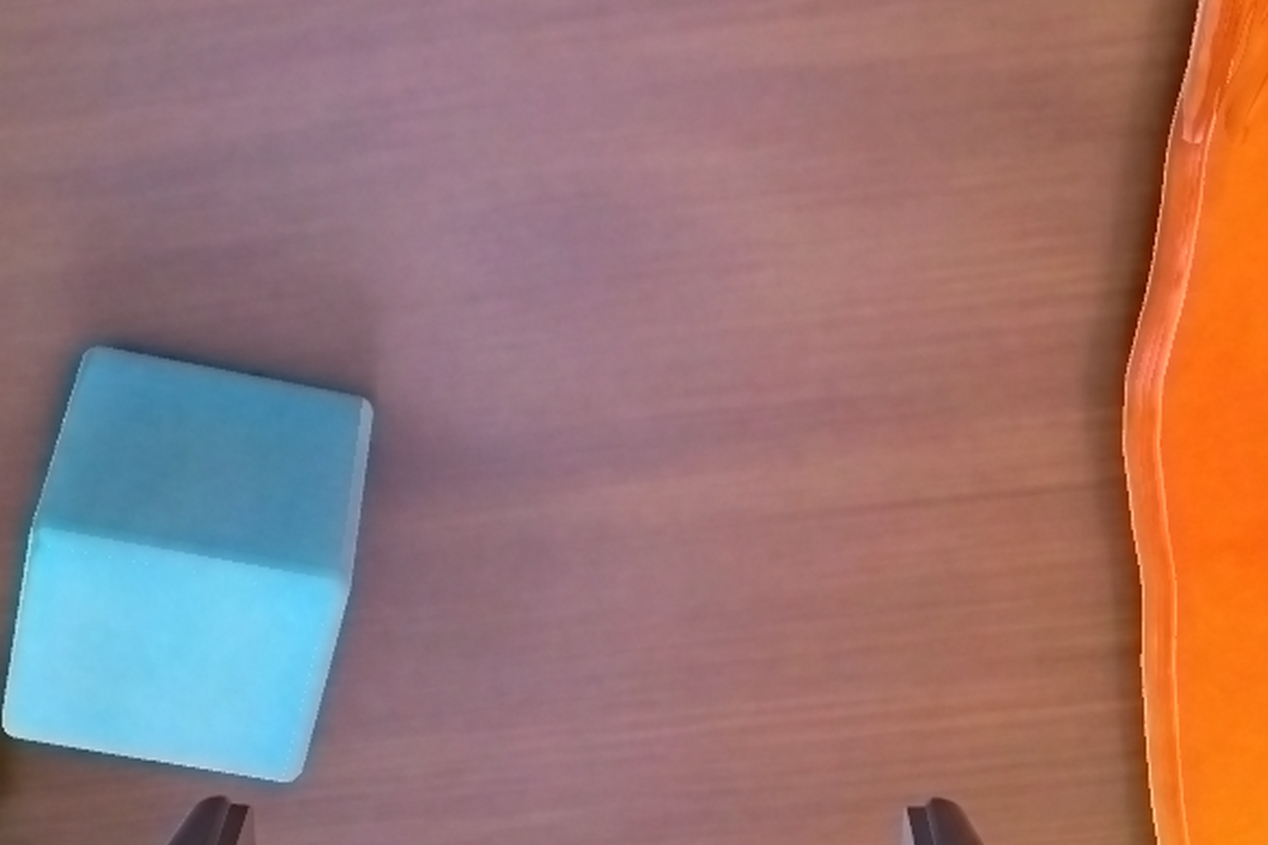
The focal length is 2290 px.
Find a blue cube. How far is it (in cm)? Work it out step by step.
Pixel: (231, 481)
Edges: (157, 759), (222, 369)
Apparent size = √((222 − 157)² + (759 − 369)²) = 395 px
True size ≈ 3.1 cm
Depth = focal length × true size ÷ apparent size = 2290 × 3.1 ÷ 395 = 18.0 cm
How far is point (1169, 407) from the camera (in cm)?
18.5
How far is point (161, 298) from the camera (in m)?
0.185
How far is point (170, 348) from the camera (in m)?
0.188
